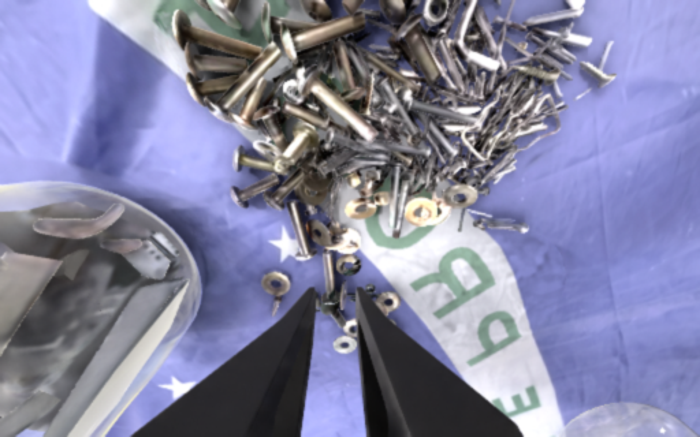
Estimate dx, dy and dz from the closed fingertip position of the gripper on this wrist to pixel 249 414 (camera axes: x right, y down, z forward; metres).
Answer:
(-0.010, -0.005, -0.072)

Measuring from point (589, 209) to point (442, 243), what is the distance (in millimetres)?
85

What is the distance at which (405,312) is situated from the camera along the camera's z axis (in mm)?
145

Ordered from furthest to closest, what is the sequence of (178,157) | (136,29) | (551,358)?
(551,358)
(178,157)
(136,29)

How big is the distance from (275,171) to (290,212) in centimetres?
2.1

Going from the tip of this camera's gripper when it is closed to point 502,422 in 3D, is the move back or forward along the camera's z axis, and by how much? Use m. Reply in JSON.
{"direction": "back", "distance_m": 0.073}

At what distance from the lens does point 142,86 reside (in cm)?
9.0

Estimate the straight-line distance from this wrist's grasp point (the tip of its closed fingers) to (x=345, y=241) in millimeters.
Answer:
29

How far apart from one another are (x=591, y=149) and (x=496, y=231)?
0.059m

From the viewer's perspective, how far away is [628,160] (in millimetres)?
112

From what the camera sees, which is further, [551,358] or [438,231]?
[551,358]

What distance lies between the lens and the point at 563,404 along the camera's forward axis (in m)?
0.193

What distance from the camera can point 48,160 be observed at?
102 millimetres

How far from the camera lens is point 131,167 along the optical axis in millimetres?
104

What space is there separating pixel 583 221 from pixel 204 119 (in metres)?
0.210

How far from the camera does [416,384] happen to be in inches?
1.77

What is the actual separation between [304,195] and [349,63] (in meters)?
0.060

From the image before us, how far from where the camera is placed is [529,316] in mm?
151

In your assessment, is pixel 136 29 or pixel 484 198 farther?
pixel 484 198

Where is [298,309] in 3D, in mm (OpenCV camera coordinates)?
(-19, 34, 80)

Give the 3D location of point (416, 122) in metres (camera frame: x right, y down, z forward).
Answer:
(0.031, -0.045, 0.100)

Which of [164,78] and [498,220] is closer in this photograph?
[164,78]

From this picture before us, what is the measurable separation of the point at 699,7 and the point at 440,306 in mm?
179

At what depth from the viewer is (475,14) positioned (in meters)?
0.086

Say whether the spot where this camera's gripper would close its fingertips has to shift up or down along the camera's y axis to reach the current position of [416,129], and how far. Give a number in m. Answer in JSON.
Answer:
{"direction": "up", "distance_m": 0.081}

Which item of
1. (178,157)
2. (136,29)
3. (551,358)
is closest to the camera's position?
(136,29)

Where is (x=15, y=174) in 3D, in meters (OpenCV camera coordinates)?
(-0.162, -0.022, 0.103)
